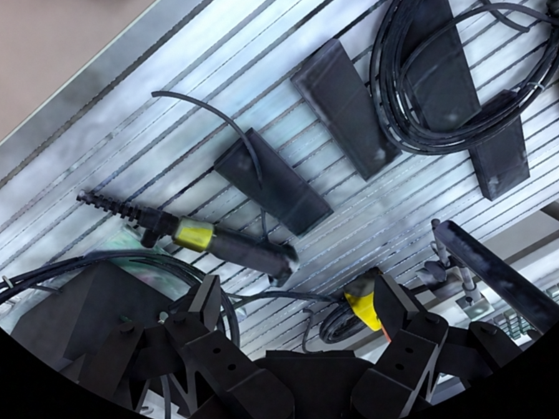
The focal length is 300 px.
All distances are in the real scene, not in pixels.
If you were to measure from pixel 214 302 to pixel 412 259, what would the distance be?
44.3 cm

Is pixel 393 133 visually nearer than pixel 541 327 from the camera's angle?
No

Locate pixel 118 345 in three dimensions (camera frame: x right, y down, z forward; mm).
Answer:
(-57, 48, 103)

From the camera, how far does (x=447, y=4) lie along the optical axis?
0.911 feet

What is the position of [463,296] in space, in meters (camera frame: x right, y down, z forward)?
(0.297, 0.140, 0.479)

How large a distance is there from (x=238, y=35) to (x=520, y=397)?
310mm

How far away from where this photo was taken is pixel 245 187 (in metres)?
0.335

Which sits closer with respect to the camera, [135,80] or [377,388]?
[377,388]

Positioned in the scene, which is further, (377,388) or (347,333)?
(347,333)

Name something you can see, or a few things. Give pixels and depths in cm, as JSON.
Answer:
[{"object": "black bar", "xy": [283, 182], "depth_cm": 34.3}, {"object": "dark gray cylinder", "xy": [259, 248], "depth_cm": 37.3}]

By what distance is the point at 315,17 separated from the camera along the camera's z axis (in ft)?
0.906

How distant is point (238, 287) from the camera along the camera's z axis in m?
0.449

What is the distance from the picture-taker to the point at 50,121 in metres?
0.273

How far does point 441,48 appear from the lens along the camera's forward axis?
29.9 centimetres

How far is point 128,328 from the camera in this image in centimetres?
11.0

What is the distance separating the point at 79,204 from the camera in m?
0.323

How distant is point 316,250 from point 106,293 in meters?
0.274

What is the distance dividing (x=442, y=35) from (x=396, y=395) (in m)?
0.334
